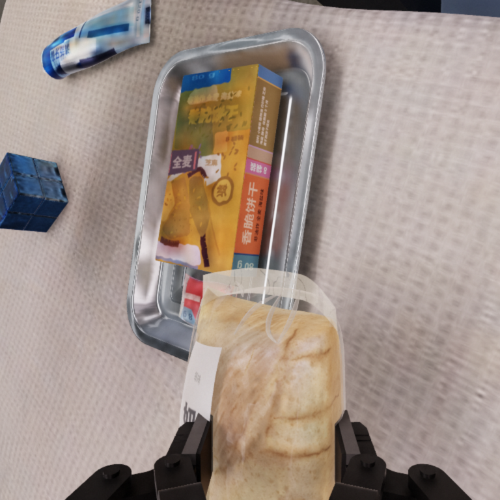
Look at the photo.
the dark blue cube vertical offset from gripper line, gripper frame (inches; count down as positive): -4
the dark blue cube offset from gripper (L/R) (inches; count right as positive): -11
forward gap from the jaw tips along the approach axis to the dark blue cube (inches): 12
